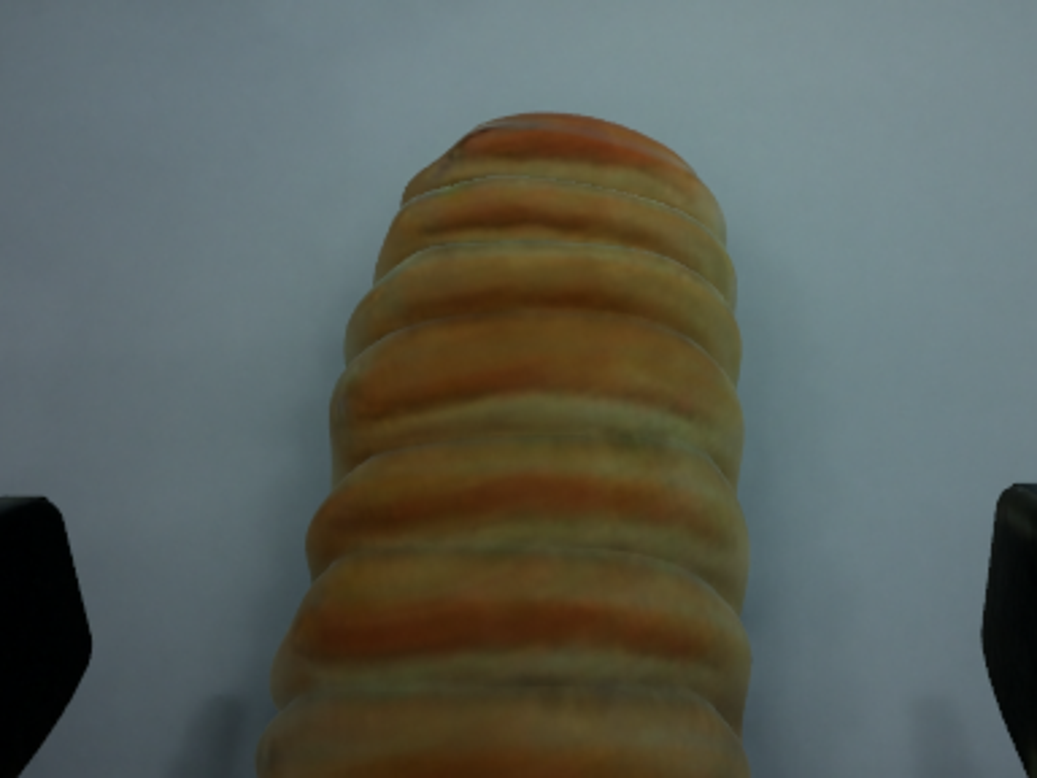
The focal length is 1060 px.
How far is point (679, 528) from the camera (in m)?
0.141
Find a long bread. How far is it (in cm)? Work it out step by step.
Pixel: (573, 374)
Edge pixels: (329, 444), (744, 444)
Apparent span = 744 - 329 = 415 px
Physical span: about 6.2 cm
Distance from the camera = focal length * physical span / apparent span = 1060 * 6.2 / 415 = 15.8 cm
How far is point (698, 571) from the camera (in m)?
0.144
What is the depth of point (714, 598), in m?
0.140
